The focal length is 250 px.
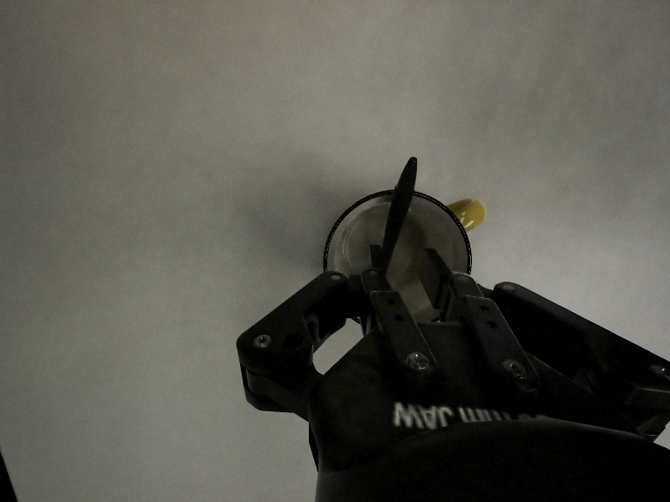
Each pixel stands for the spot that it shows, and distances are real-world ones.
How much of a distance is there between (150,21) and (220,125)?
0.360ft

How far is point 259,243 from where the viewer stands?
0.256 meters

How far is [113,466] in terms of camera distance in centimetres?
30.2

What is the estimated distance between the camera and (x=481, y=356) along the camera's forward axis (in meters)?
0.075

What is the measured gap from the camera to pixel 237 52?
0.233 metres

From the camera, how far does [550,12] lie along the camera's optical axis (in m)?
0.216

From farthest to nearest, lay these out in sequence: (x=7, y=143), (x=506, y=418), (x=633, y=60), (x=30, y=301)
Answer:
(x=30, y=301), (x=7, y=143), (x=633, y=60), (x=506, y=418)

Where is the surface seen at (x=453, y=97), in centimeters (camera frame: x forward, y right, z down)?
(22.9, 10.7, -14.0)

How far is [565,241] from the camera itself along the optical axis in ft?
0.792

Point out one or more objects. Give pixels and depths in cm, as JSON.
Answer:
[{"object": "black pen", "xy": [404, 190], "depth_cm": 14.3}]

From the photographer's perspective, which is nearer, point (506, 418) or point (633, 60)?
point (506, 418)

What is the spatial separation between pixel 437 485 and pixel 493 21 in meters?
0.322

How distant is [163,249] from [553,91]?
400 millimetres

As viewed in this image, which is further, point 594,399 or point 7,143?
point 7,143

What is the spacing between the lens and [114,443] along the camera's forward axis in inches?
11.70

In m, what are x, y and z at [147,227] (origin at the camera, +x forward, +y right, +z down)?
(0.260, -0.193, -0.025)

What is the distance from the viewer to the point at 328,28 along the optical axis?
22.7 centimetres

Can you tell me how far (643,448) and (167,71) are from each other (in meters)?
0.346
